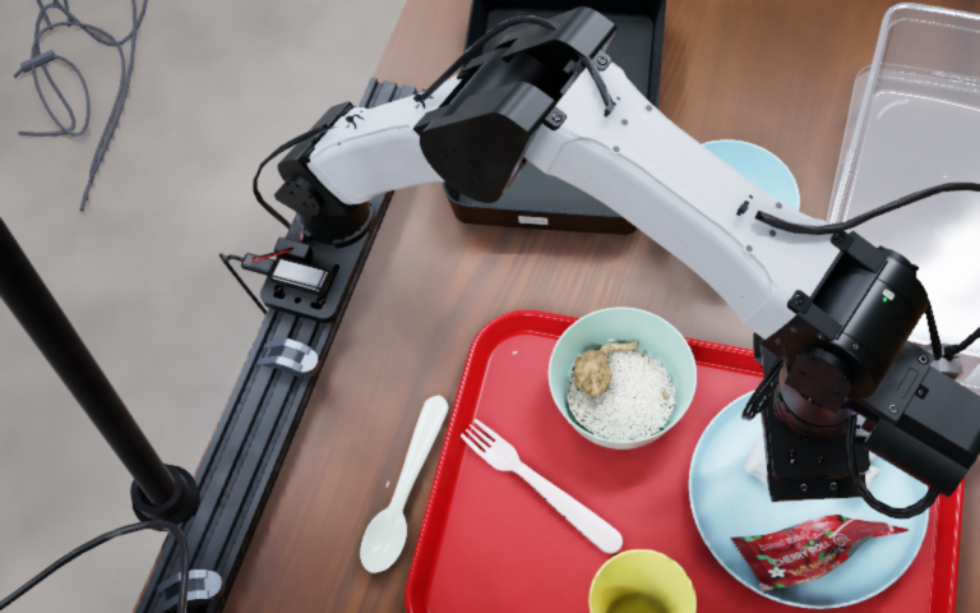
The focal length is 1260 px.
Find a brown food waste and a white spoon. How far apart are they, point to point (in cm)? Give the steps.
Brown food waste: at (588, 369), depth ≈ 102.9 cm
White spoon: at (384, 538), depth ≈ 101.4 cm
Gap in the image plane ≈ 21.4 cm
Depth gap = 102.9 - 101.4 = 1.5 cm
Distance = sqrt(gap in the image plane^2 + depth gap^2) = sqrt(21.4^2 + 1.5^2) = 21.5 cm
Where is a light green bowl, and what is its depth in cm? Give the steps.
Position in the image: (591, 335)
Opposite edges: (576, 321), (668, 428)
Span in pixels = sqrt((668 - 576)^2 + (428 - 321)^2) = 141 px
Real span ≈ 11.6 cm
Depth = focal length * real span / span in pixels = 1260 * 11.6 / 141 = 103.7 cm
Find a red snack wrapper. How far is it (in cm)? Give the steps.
Position in the image: (776, 554)
Opposite edges: (747, 565), (906, 527)
Span in pixels = sqrt((906 - 747)^2 + (565 - 527)^2) = 163 px
Real span ≈ 13.1 cm
Depth = focal length * real span / span in pixels = 1260 * 13.1 / 163 = 101.3 cm
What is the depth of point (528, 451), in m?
1.038
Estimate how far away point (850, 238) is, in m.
0.713
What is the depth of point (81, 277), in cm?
204.3
